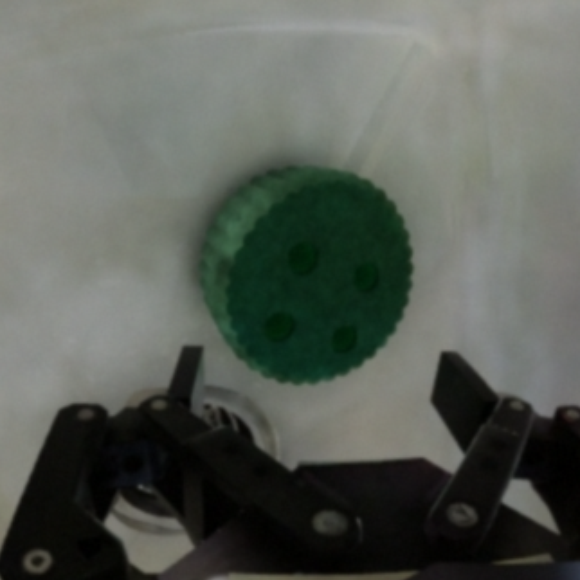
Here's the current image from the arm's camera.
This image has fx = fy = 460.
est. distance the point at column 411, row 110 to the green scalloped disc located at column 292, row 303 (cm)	12.8
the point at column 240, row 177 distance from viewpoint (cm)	20.9
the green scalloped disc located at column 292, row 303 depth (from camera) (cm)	19.5
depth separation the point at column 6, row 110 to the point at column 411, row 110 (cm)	7.5
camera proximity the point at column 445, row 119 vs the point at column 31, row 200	point at column 31, row 200
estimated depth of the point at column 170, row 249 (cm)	20.8
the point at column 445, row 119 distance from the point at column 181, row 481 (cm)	22.9
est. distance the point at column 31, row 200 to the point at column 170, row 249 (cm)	6.8
